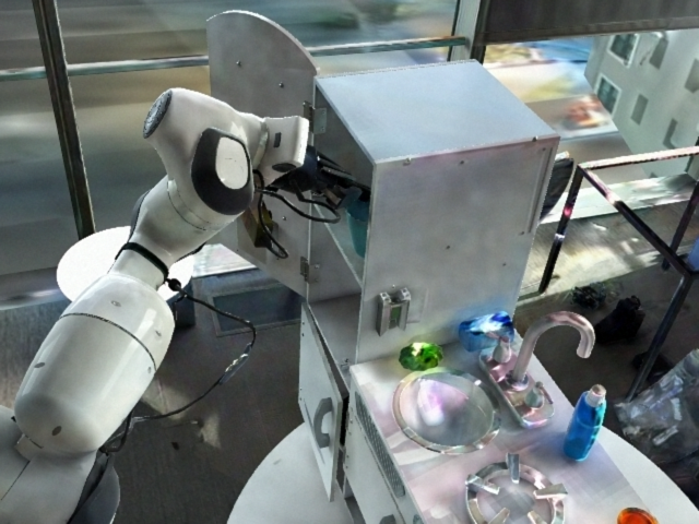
distance the sink basin near (461,427) to the blue dish soap bottle near (578,447) ... 8 inches
the spot at (448,309) camera depth ... 48 inches
the spot at (380,170) distance to camera ... 39 inches
the spot at (418,212) camera distance ... 42 inches
the blue dish soap bottle near (578,447) distance from viewpoint ... 42 inches
Distance (the spot at (389,145), the spot at (534,448)) ... 19 inches
distance camera to the sink basin near (461,427) ... 47 inches
the spot at (395,175) depth value ... 39 inches
